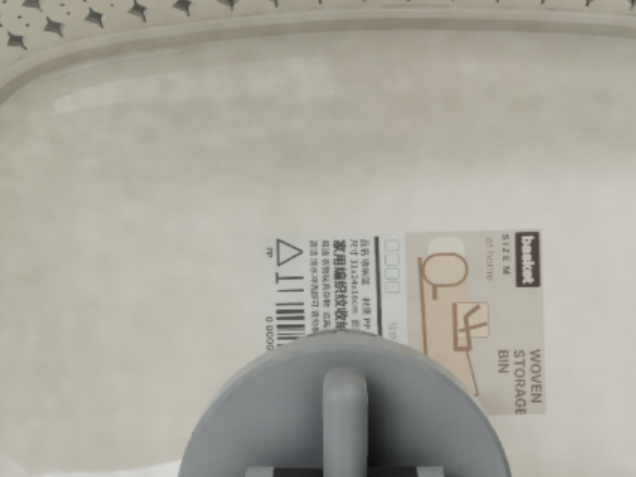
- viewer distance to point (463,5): 309 millimeters
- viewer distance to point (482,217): 313 millimeters
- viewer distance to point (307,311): 314 millimeters
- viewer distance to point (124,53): 319 millimeters
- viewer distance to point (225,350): 316 millimeters
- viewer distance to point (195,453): 214 millimeters
